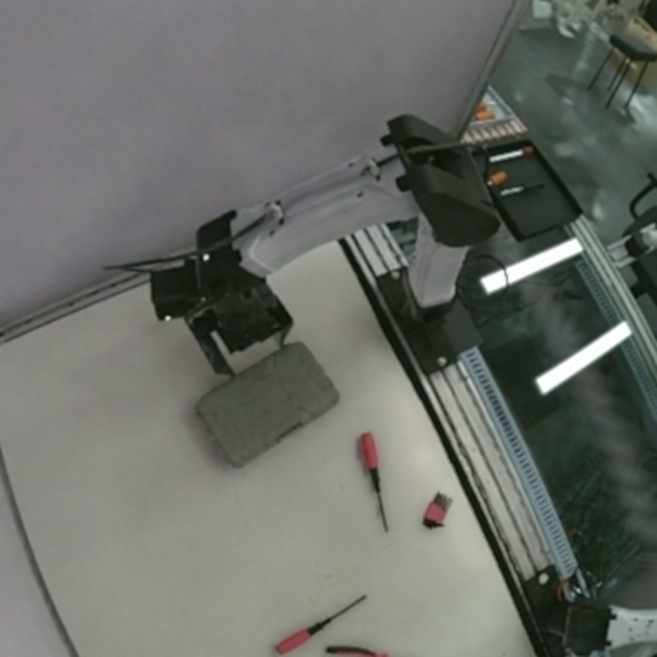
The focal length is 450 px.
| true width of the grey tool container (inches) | 5 |
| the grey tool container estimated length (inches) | 8 |
